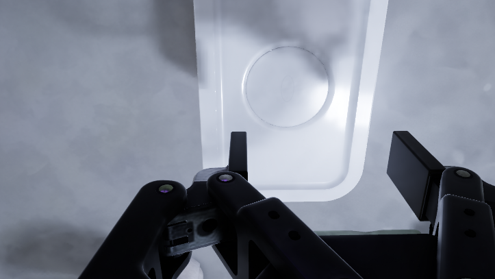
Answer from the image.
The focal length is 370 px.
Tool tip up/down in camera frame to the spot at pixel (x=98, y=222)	Down
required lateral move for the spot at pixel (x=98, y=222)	Left
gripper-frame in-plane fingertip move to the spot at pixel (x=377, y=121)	Right by 11 centimetres, then down by 8 centimetres
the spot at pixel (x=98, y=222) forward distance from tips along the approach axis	22 centimetres
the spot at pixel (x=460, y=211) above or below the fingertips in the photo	Below
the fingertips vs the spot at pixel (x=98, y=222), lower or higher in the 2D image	Higher
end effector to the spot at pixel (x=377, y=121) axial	22 centimetres
